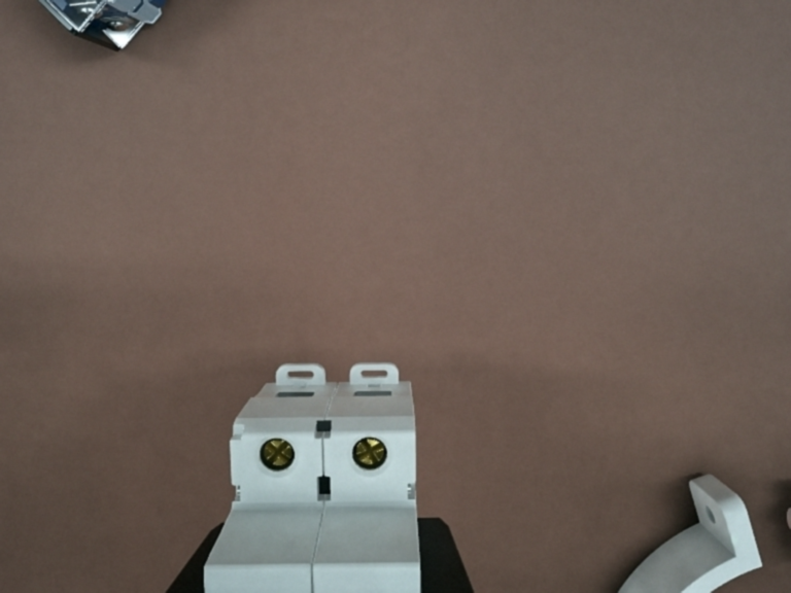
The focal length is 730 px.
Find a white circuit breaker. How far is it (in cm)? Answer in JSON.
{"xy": [319, 441], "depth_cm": 14.3}
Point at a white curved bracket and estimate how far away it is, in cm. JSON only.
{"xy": [708, 544], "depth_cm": 23.1}
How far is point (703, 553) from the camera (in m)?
0.228
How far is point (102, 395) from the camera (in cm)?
23.5
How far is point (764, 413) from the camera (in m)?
0.239
